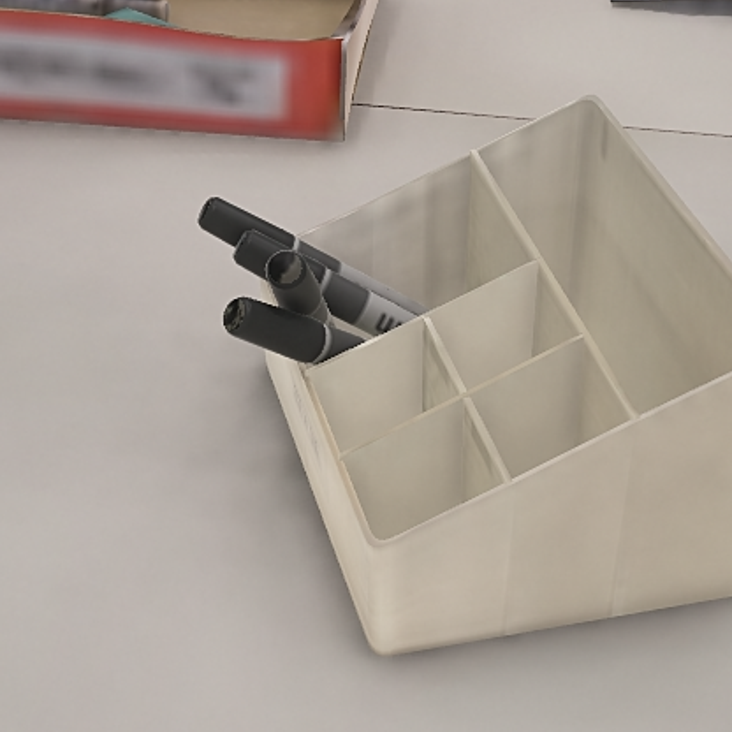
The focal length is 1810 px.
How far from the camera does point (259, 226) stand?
822 mm

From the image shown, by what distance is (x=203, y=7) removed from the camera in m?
1.221

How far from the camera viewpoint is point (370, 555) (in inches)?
26.43

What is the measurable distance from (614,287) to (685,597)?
17.4 centimetres

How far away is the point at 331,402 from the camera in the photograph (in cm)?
77.0

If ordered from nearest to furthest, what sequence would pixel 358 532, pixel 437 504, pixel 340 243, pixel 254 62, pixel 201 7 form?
pixel 358 532, pixel 437 504, pixel 340 243, pixel 254 62, pixel 201 7

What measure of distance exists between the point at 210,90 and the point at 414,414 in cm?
34.6

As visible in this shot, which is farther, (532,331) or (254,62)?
(254,62)

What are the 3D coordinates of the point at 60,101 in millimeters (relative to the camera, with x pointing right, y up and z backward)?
(-178, 155, -1074)

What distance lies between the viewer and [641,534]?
0.694 metres

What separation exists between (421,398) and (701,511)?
0.467 ft

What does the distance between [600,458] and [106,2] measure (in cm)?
63.6

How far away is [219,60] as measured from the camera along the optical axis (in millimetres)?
1047

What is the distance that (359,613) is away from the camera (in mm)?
713

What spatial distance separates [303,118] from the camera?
3.474 feet

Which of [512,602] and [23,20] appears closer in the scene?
[512,602]

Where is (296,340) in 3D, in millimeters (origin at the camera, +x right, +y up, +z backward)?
(-29, 10, -747)
